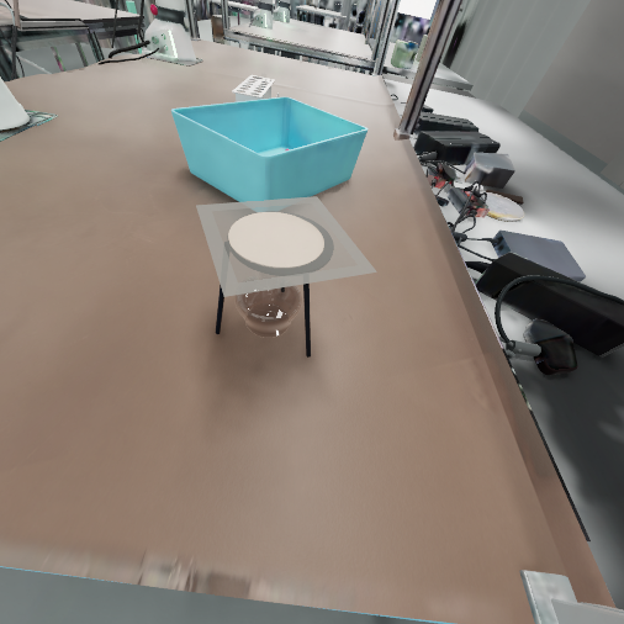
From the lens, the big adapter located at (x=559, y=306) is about 41.4 cm away.
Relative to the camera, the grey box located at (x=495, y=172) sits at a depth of 81.0 cm.
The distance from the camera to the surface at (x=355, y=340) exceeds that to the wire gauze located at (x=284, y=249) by 10.6 cm.
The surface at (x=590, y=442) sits 30.5 cm from the camera.
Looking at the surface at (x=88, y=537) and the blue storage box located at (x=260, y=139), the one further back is the blue storage box located at (x=260, y=139).
